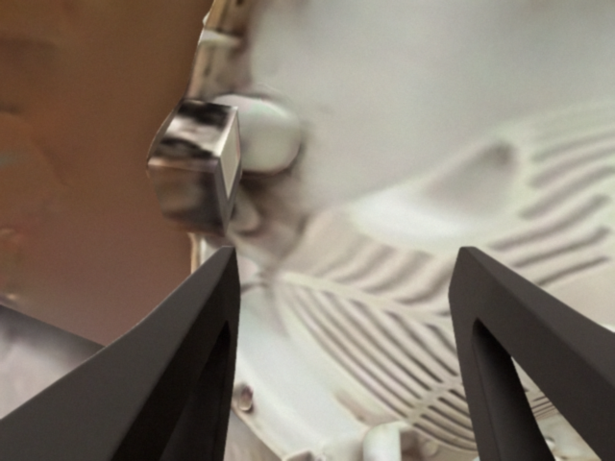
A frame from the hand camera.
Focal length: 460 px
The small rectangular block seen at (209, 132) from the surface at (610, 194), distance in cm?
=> 12.8 cm
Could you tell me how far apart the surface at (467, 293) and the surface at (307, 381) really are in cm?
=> 12.8 cm
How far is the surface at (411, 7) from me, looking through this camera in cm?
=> 14.1 cm
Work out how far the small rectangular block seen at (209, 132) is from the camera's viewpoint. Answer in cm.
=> 13.9 cm
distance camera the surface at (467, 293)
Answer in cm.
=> 8.8 cm
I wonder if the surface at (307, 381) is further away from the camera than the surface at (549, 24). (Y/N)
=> Y
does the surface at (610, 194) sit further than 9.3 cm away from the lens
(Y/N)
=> Y
